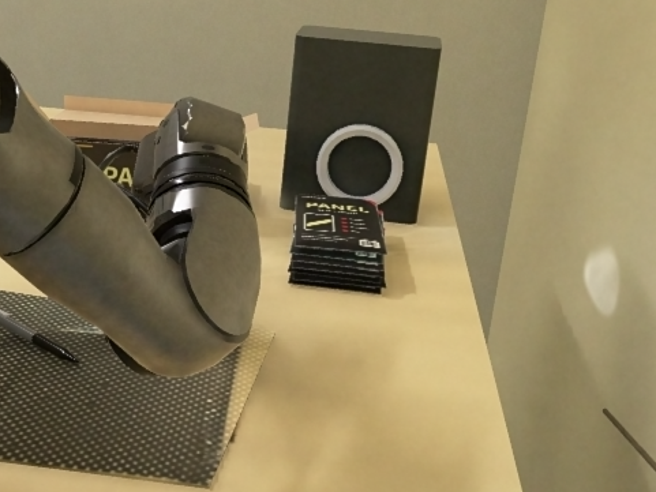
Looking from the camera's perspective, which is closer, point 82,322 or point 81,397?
point 81,397

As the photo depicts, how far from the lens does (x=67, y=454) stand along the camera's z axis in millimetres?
671

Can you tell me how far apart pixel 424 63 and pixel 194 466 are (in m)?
0.63

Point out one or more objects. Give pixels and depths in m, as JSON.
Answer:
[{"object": "black speaker", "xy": [366, 116], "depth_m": 1.194}, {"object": "black packet", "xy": [328, 232], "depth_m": 1.040}]

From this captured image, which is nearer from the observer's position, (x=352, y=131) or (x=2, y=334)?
(x=2, y=334)

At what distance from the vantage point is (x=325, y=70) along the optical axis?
1181 millimetres

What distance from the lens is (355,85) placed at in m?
1.18

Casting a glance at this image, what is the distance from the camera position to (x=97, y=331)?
854 mm

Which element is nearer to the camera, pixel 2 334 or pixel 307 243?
pixel 2 334

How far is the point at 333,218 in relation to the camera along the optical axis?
108.5 centimetres

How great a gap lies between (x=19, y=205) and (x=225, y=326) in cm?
14.0

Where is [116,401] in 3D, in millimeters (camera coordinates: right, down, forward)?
(-151, 111, 746)

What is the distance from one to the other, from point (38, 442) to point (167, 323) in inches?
7.70

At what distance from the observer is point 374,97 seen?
1.19 meters

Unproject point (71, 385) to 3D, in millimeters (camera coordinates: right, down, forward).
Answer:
(-188, 102, 761)

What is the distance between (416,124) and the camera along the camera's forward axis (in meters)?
1.19

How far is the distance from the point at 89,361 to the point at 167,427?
4.49 inches

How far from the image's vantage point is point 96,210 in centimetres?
50.3
